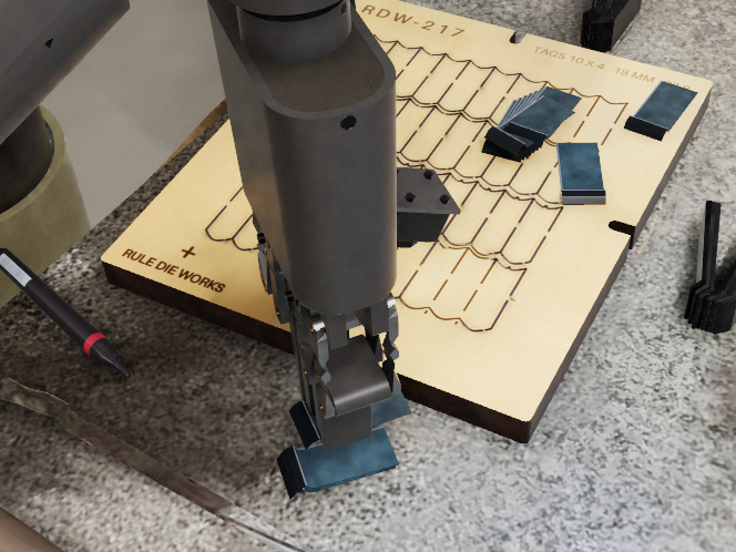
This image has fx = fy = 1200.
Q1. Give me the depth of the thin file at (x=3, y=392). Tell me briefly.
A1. I'd estimate 59.8 cm.

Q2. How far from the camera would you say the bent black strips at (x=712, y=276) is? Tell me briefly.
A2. It's roughly 61.1 cm from the lens.

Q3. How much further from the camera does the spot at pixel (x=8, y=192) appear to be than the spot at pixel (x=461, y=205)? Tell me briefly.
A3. 10.0 cm farther.

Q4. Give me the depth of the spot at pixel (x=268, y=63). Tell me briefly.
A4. 38.7 cm from the camera.

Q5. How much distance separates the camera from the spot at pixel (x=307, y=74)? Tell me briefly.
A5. The spot at pixel (x=307, y=74) sits about 38.2 cm away.

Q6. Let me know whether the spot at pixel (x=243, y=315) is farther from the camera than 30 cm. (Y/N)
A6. Y

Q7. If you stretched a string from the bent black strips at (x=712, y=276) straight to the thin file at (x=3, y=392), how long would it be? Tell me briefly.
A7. Straight line: 36.3 cm.

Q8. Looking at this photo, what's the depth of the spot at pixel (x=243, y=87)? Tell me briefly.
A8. The camera is 40.1 cm from the spot at pixel (x=243, y=87).

